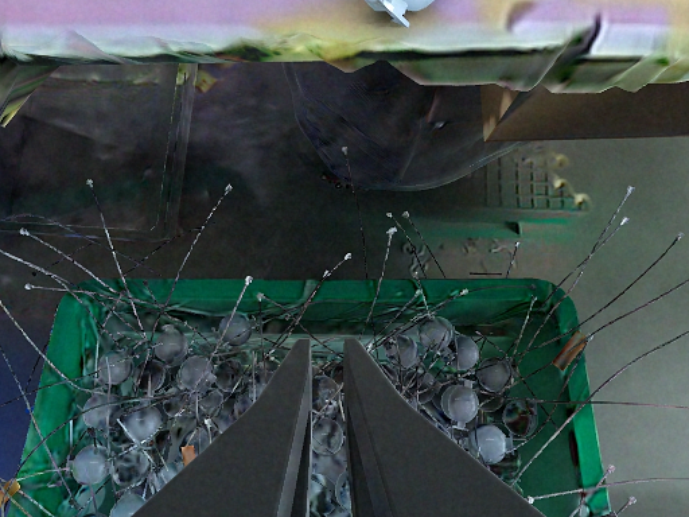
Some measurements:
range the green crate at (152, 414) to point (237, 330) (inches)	3.1
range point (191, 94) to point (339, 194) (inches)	12.7
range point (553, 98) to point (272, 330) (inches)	10.7
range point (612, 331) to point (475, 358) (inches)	23.5
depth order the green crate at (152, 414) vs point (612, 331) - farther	point (612, 331)
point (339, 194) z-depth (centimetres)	87.1
